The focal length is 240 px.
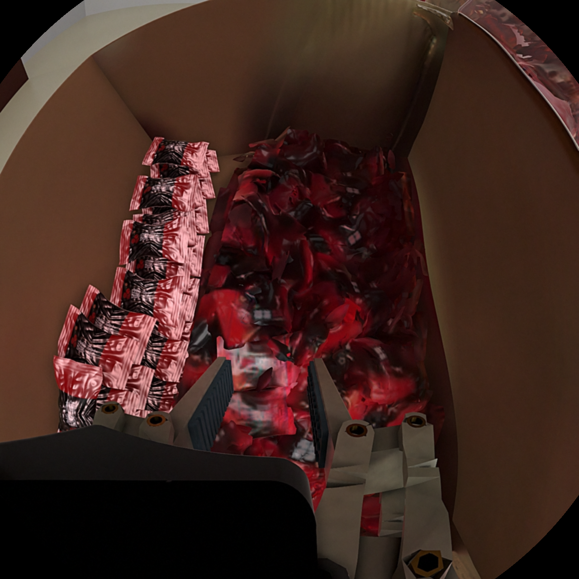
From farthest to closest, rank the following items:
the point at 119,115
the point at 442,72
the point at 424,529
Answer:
the point at 119,115 > the point at 442,72 > the point at 424,529

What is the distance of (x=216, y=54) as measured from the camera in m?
0.127

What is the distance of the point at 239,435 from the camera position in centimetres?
13.6

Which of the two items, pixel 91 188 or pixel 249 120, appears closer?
pixel 91 188

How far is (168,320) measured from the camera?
0.175m

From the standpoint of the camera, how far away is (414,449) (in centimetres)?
4.7

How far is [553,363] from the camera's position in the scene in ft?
0.181

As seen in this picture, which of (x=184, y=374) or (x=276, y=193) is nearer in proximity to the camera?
(x=184, y=374)

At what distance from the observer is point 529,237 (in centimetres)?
7.1

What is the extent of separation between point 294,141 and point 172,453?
25.1cm

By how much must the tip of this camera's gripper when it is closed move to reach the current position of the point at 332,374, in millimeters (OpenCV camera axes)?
(41, 17, 48)

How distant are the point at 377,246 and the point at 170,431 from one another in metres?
0.208

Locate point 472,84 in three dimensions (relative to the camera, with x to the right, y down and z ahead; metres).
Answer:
(0.113, -0.127, 0.082)

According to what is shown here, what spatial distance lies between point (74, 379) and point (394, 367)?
0.214 m

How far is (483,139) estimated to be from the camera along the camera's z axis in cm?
9.2

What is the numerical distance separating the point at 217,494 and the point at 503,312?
151 mm

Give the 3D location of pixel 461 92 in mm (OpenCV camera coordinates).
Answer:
(119, -136, 99)

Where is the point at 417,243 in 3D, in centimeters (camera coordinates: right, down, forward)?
(9.3, -3.4, 16.0)

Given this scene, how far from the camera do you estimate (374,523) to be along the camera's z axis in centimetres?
12.9

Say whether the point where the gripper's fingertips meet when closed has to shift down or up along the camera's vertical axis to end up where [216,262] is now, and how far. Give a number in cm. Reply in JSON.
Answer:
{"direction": "up", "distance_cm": 6.6}

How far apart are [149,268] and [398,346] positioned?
0.212 metres

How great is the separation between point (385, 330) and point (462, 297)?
68 mm

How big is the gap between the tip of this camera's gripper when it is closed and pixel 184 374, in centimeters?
7.5

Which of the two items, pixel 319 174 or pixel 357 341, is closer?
pixel 357 341

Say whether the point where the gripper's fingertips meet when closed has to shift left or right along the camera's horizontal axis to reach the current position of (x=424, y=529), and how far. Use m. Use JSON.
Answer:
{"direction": "right", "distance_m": 0.035}

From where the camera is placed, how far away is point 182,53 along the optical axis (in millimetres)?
119

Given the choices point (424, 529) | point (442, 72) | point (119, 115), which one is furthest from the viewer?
point (119, 115)
